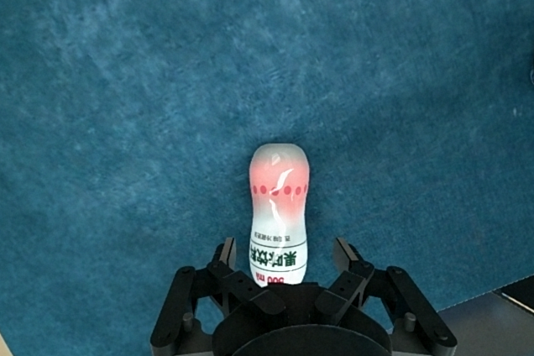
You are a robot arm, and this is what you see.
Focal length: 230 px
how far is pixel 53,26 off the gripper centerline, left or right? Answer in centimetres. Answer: left by 26.7
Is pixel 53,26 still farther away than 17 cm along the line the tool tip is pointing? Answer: no
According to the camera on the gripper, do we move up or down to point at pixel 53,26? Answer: up
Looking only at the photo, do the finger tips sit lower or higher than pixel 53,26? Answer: lower
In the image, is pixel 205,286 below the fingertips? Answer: yes
